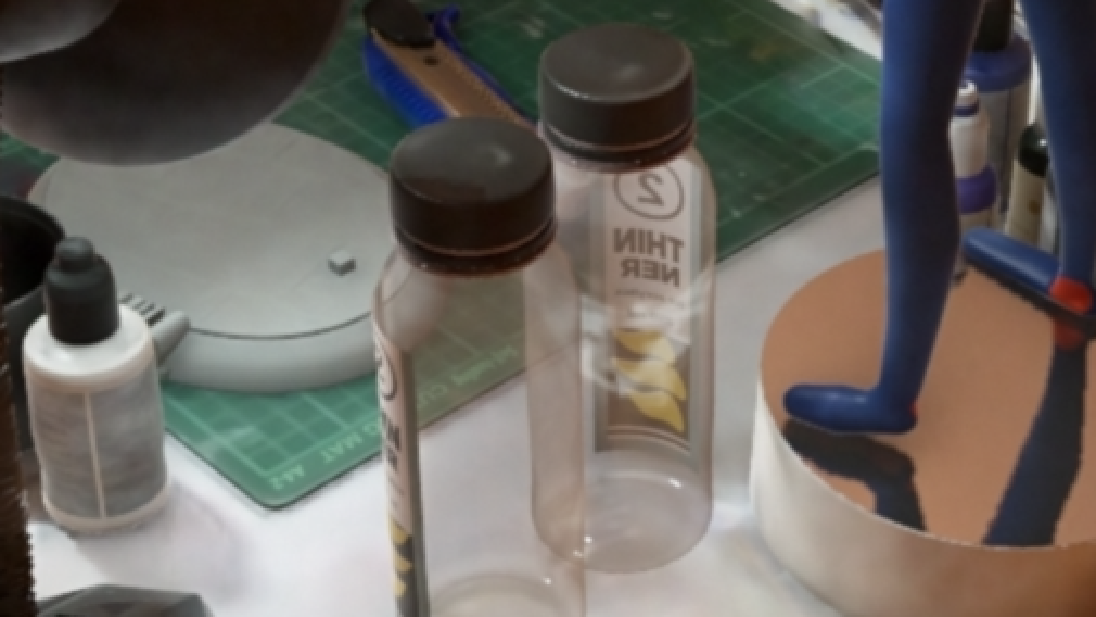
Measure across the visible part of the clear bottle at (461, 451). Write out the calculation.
Physical size: about 5.1 cm
Edges: (382, 453), (583, 448)
Size in the image = sqrt((583 - 382)^2 + (453 - 448)^2) = 201 px
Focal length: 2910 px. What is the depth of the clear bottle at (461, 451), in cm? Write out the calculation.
Depth = focal length * physical size / size in the image = 2910 * 5.1 / 201 = 73.8 cm
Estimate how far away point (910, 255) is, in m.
0.760
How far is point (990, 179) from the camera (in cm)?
88.7
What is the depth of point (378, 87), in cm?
98.7
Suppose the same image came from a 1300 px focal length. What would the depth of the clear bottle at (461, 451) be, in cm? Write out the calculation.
Depth = focal length * physical size / size in the image = 1300 * 5.1 / 201 = 33.0 cm
